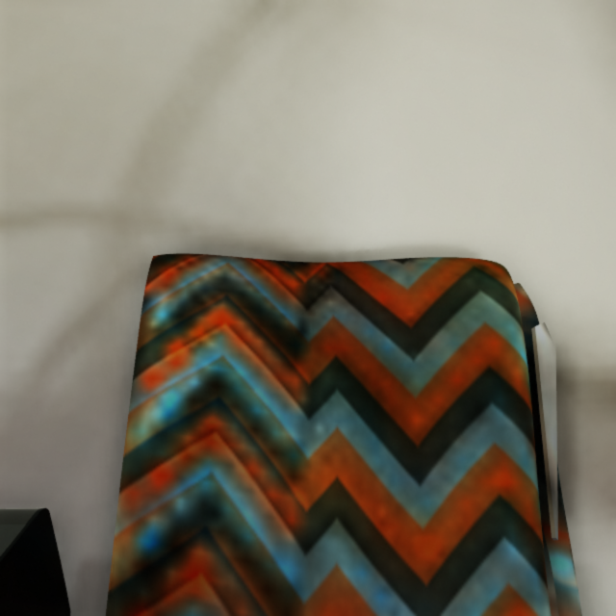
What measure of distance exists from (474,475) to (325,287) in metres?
0.044

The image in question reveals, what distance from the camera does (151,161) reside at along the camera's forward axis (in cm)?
11.4

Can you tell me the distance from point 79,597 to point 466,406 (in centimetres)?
8.2

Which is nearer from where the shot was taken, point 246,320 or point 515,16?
point 246,320

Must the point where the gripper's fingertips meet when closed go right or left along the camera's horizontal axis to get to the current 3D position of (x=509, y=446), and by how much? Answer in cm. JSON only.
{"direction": "right", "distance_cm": 3.0}

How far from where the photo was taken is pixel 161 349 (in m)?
0.088

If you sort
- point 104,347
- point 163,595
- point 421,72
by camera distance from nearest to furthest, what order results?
point 163,595 < point 104,347 < point 421,72

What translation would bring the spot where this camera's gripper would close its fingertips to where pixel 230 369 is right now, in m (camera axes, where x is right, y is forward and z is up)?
(-0.020, 0.004, 0.023)

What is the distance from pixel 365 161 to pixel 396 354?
0.183 feet

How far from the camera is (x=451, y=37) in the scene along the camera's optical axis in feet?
0.412

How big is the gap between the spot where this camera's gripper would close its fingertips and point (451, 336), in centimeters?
3.7

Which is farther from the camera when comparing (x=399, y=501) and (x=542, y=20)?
(x=542, y=20)

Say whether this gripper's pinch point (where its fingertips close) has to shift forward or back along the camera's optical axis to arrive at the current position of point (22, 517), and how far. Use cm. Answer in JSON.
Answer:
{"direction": "back", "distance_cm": 1.8}

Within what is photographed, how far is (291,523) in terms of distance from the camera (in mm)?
75

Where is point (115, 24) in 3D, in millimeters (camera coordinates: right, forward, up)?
(-56, 129, 83)

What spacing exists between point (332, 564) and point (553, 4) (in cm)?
15.8

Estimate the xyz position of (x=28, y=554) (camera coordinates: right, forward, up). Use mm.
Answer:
(-38, 59, -33)

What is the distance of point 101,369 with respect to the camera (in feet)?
0.321

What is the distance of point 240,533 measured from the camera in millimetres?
75

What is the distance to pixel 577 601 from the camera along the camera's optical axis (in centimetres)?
7.7

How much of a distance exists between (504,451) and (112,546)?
0.077 metres

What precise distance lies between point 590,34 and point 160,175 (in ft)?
0.416

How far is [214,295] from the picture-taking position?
0.090 meters

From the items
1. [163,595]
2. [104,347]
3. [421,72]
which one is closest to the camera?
[163,595]

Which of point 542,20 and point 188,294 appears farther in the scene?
point 542,20

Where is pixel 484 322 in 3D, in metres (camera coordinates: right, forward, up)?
(0.034, 0.084, -0.003)

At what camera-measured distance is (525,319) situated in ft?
0.304
